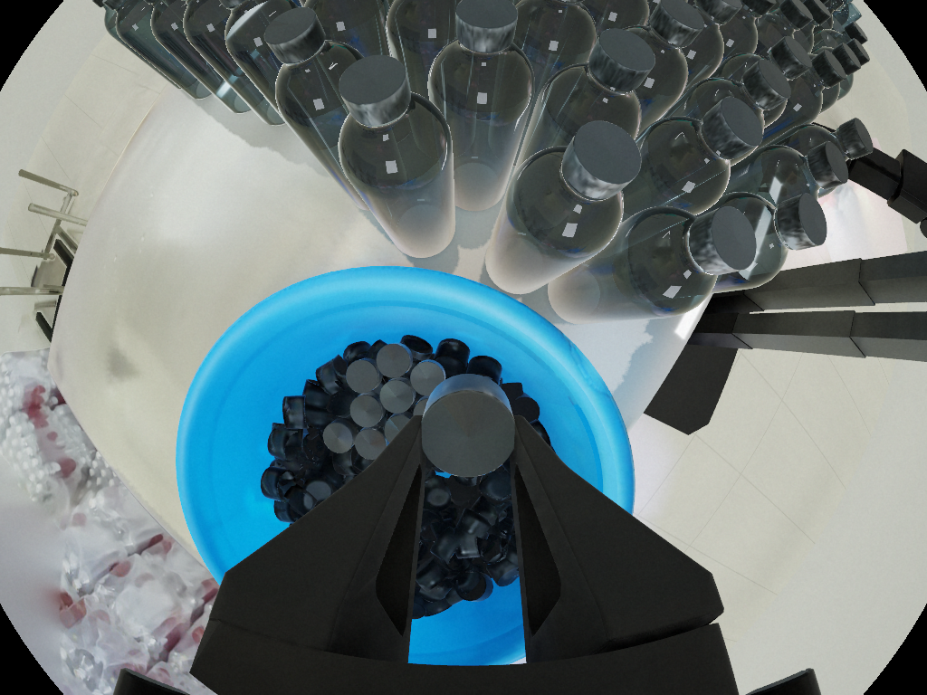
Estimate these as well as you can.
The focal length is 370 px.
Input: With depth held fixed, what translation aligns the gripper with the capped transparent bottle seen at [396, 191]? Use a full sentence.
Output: Depth aside, aligning with the capped transparent bottle seen at [396, 191] needs a move of 36 millimeters to the left and 58 millimeters up.
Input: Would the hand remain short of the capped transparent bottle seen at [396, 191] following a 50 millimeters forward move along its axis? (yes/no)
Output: Yes
